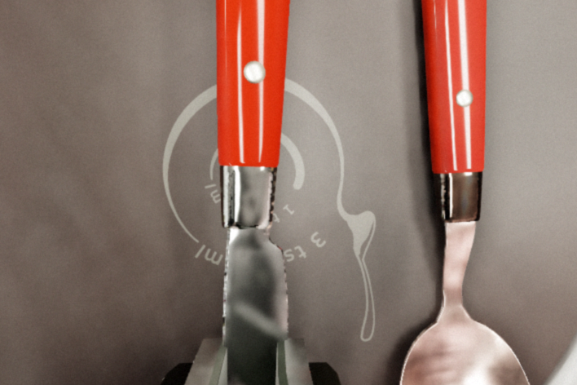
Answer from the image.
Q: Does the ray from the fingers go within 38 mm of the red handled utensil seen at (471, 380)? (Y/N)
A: N
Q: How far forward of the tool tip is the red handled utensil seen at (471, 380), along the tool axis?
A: 2.2 cm
